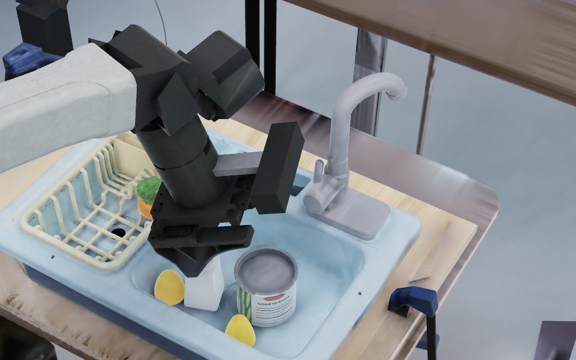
Work out how far the grey faucet spout at (395, 92) is from the camera's viewpoint. Answer in inches.
41.8
So how far away from us is the spot at pixel (282, 350) in this picture in inches?
42.1
Report the depth value at the grey faucet knob at (319, 203). Answer in inches.
42.4
Of the spot at pixel (58, 47) and the spot at pixel (217, 295), which lies nearer to the camera?
spot at pixel (217, 295)
Let me know the depth of the yellow dish rack at (127, 143). Answer in inches.
46.9
Estimate how far from the lens the spot at pixel (184, 195) is. Answer in inches.
37.4
From where this photo was taken, how far away is the spot at pixel (364, 201) in inches?
44.5
